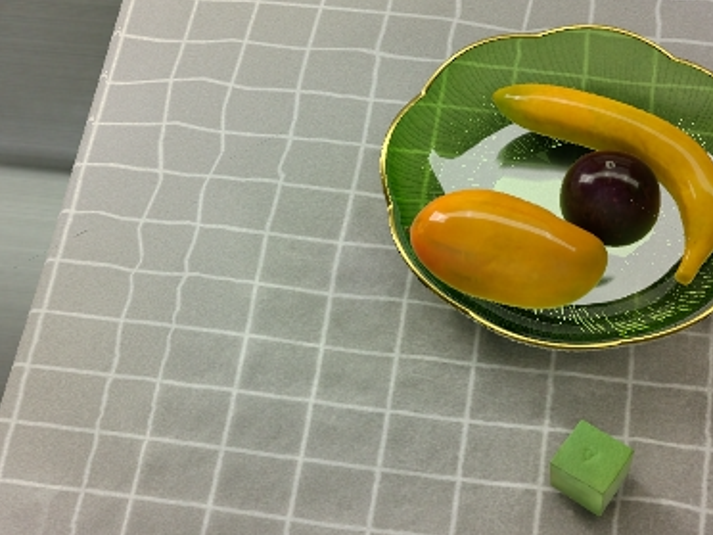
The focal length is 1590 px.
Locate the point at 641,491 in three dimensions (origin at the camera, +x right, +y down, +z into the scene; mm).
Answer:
(166, 131, 930)

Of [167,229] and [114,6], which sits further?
[114,6]

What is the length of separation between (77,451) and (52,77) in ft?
3.92

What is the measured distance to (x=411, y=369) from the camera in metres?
0.98

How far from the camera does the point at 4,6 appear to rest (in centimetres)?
214.7

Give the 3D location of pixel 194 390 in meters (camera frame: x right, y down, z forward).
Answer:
(-0.100, 0.075, 0.979)

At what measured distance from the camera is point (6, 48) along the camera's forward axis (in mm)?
2108

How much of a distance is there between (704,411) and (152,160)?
0.40m

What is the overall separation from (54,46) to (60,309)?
1157 mm

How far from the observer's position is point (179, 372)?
38.81 inches

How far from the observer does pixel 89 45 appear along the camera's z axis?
2105 mm

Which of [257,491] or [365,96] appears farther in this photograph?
[365,96]

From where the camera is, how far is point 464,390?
38.17 inches

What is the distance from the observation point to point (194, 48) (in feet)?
3.68

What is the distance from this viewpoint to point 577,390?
0.96m

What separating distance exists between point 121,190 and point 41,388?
0.15 meters

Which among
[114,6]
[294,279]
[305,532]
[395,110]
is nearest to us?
[305,532]
